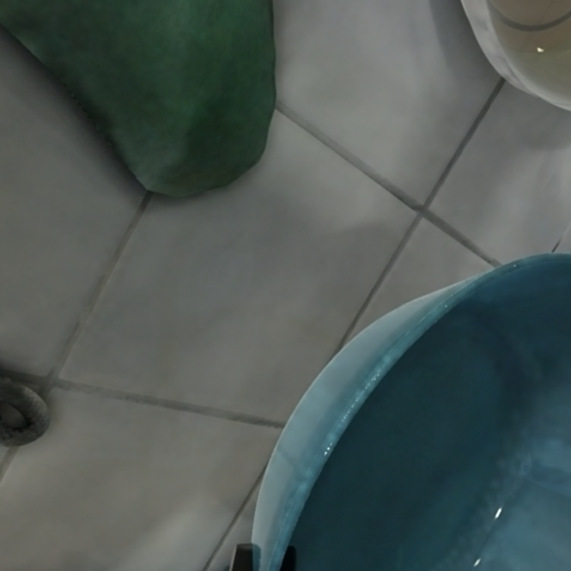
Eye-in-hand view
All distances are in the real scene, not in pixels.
Q: What's the spatial distance between the spot at pixel (x=513, y=476) and the spot at pixel (x=119, y=8)? A rough figure will do.
A: 19 cm
Q: i need the depth for the spot at pixel (x=477, y=124)
A rough figure will do.
A: 24 cm
Q: distance from camera to the spot at pixel (x=255, y=476)? A rough figure will do.
A: 26 cm
Q: How much deeper does the spot at pixel (x=243, y=442) sit in the image than the spot at pixel (x=513, y=476)? A rough figure will do.
A: 5 cm
